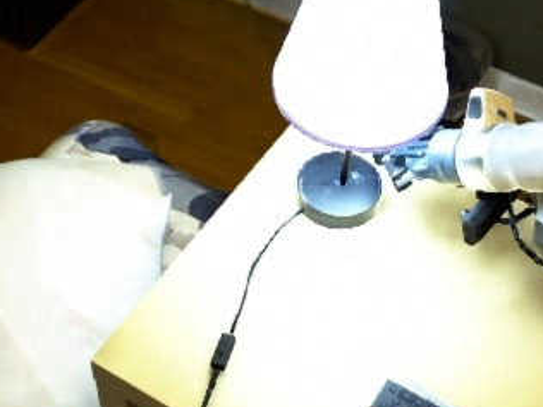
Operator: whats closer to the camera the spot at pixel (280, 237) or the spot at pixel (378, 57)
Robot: Pretty sure it's the spot at pixel (378, 57).
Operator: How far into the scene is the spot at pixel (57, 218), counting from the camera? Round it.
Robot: Close to 2.1 m.
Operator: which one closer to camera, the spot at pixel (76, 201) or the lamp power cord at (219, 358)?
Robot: The lamp power cord at (219, 358) is closer to the camera.
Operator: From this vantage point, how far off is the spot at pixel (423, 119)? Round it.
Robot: The camera is 1.5 m from the spot at pixel (423, 119).
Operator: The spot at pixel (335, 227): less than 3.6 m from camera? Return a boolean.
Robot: True
